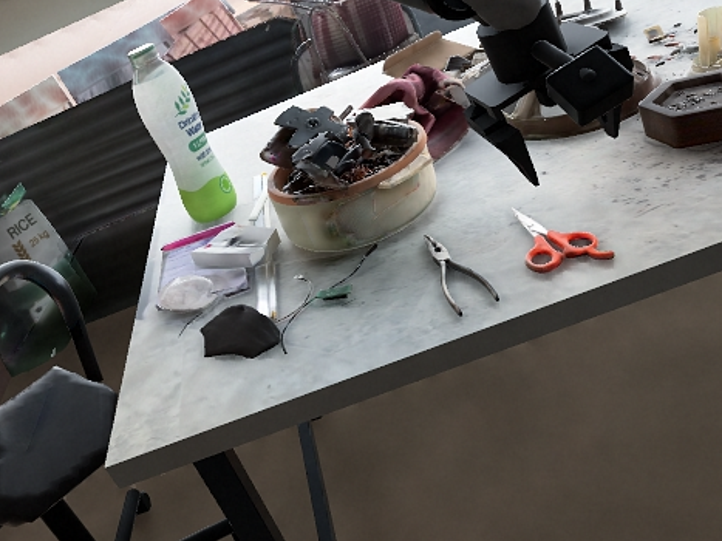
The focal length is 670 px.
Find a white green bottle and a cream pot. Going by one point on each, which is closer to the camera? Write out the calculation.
White green bottle: pixel (173, 138), depth: about 95.2 cm
Cream pot: pixel (390, 200), depth: about 74.8 cm
Comparison: 74.8 < 95.2
Closer to the camera: cream pot
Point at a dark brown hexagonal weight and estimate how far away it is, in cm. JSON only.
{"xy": [679, 124], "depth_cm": 68.1}
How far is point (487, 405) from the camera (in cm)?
152.8
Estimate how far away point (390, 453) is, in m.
1.518
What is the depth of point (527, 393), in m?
1.513
